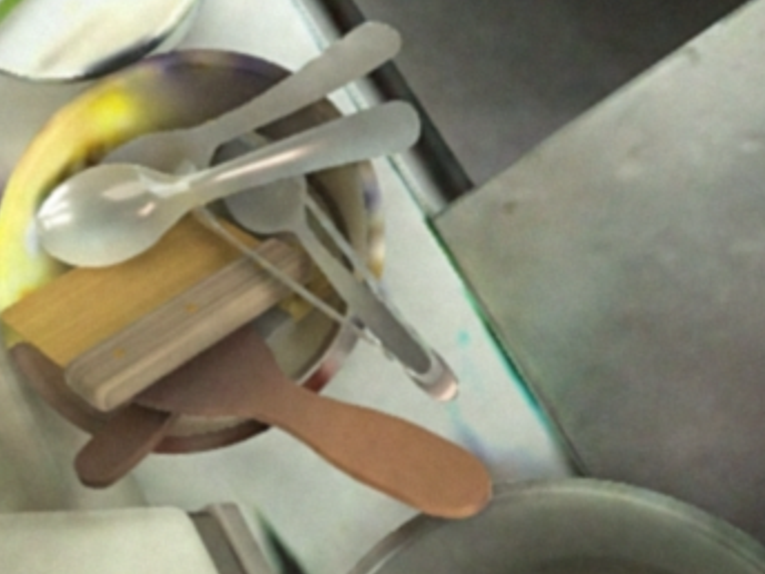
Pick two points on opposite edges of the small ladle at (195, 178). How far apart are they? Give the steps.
Real size ~ 17.2 cm
Edge pixels: (40, 240), (397, 100)
Size in the image = sqrt((397 - 40)**2 + (240 - 100)**2) = 383 px
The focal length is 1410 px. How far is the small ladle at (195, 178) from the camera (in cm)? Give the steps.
Depth = focal length * real size / size in the image = 1410 * 17.2 / 383 = 63.3 cm
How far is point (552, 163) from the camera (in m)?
0.604
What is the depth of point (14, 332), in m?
0.601
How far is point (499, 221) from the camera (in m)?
0.609
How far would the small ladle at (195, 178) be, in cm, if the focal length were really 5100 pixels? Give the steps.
Depth = focal length * real size / size in the image = 5100 * 17.2 / 383 = 229.0 cm
